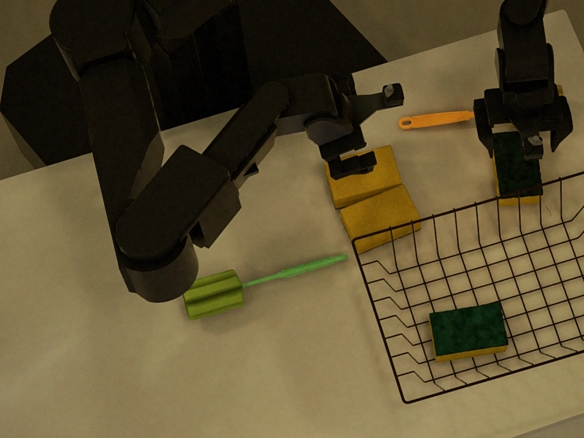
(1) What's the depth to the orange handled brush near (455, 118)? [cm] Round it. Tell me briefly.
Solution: 250 centimeters.
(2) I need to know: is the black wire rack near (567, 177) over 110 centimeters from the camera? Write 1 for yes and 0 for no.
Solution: 1
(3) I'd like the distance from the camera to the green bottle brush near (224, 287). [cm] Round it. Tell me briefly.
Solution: Estimated at 239 centimeters.
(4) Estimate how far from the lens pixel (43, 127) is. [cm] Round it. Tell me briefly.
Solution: Somewhere near 308 centimeters.
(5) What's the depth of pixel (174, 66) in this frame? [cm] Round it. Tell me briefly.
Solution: Its depth is about 277 centimeters.
